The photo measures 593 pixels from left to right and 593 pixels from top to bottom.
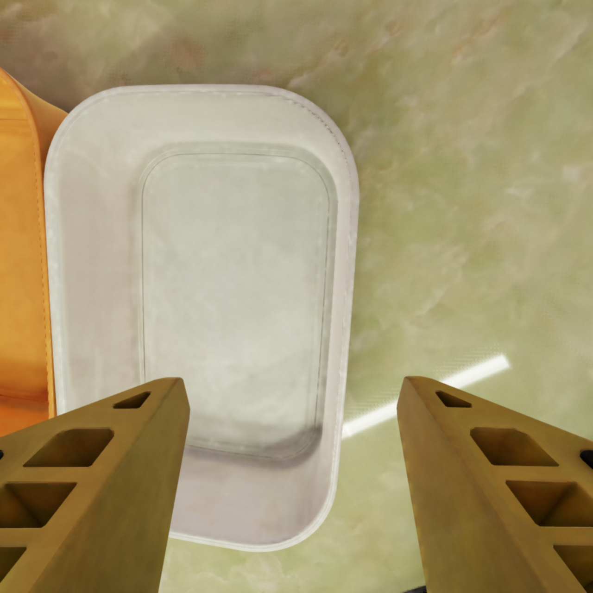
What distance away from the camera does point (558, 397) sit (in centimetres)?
24.1

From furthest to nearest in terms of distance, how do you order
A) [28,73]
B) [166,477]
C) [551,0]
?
[28,73] → [551,0] → [166,477]

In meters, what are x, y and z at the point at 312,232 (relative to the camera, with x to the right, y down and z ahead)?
(0.010, -0.041, 0.246)

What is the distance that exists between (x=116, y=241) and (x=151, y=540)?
213 millimetres

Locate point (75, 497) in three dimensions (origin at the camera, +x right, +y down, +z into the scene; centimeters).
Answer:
(-3.0, 2.8, 5.3)

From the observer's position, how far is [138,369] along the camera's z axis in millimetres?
281

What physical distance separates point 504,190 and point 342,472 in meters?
0.213

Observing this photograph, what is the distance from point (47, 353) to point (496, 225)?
272 mm

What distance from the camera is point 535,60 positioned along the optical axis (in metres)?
0.214

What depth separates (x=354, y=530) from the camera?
0.280 metres

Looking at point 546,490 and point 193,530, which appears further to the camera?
point 193,530

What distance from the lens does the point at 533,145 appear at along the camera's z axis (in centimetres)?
22.1

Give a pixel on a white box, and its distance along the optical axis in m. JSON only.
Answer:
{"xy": [220, 268], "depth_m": 0.260}

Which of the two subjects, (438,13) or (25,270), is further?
(25,270)

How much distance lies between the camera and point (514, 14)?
0.695 feet

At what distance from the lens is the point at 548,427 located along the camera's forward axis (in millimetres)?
69

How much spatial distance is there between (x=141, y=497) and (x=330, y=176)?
0.204 metres

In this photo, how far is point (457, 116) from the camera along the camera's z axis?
225 millimetres
